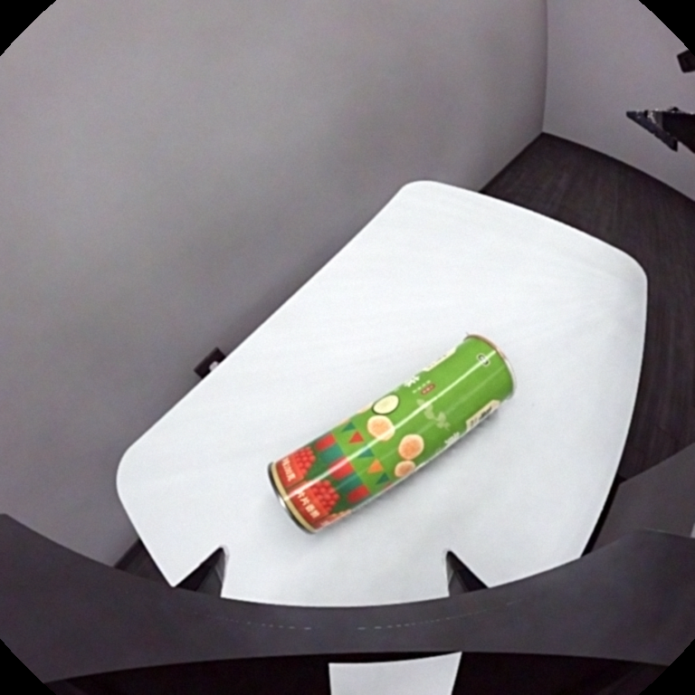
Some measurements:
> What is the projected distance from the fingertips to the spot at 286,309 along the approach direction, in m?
0.312 m
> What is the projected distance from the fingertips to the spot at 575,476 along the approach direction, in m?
0.102 m
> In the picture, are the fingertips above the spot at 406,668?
yes
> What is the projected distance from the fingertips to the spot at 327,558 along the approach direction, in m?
0.096 m
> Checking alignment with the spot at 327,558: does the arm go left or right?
left
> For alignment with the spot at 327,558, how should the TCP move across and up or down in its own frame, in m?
0.012 m to the left, 0.116 m down
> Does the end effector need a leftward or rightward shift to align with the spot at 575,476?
right
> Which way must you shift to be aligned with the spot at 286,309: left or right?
left
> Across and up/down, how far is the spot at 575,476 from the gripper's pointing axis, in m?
0.213 m to the right, 0.054 m down
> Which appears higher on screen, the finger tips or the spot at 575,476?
the spot at 575,476
